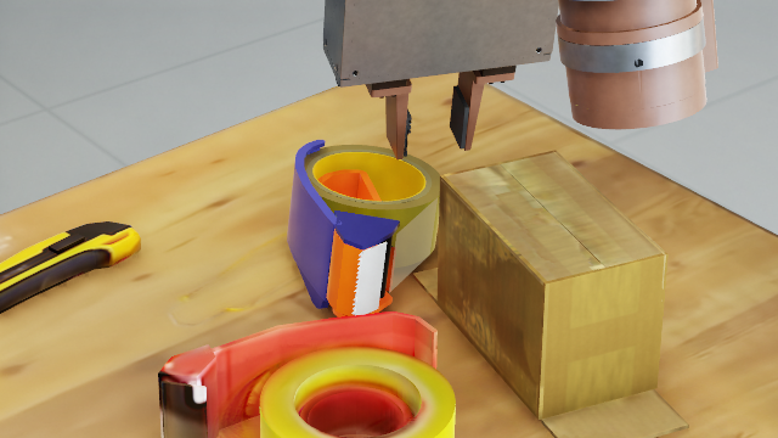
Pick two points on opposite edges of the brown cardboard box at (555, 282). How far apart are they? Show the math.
Real size ≈ 21.5 cm
Endpoints: (457, 171), (684, 429)
Size in the image = √((684 − 457)² + (429 − 171)²) = 344 px
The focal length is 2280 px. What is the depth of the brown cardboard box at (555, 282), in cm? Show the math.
Depth = focal length × real size / size in the image = 2280 × 21.5 / 344 = 142.5 cm
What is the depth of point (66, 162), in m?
3.282
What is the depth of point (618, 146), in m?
3.338
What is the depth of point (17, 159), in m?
3.287
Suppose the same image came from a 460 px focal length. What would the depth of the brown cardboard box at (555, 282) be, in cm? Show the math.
Depth = focal length × real size / size in the image = 460 × 21.5 / 344 = 28.8 cm
